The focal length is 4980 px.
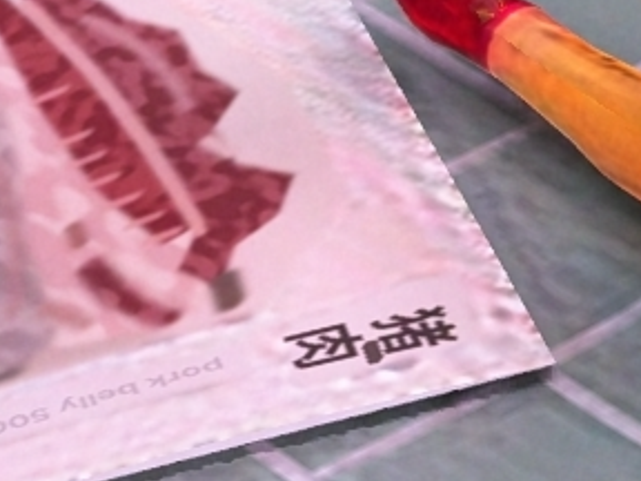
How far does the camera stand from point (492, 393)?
683 mm

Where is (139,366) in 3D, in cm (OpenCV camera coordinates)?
(-2.5, 1.8, 69.3)

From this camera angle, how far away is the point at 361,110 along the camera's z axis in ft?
2.44

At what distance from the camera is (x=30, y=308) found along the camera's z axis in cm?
70.9

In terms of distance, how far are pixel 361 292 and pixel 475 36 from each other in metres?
0.05

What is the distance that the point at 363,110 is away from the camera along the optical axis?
2.435 feet

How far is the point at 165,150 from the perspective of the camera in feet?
2.43

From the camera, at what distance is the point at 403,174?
72.6 cm

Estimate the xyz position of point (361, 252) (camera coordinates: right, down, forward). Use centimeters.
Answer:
(0.6, 0.2, 71.0)

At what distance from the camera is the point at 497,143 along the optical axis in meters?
0.73

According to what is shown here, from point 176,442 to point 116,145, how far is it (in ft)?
0.26

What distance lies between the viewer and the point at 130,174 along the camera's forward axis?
2.411ft

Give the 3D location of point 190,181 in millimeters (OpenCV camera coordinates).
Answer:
(-19, -9, 731)

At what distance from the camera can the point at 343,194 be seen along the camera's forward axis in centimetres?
72.4
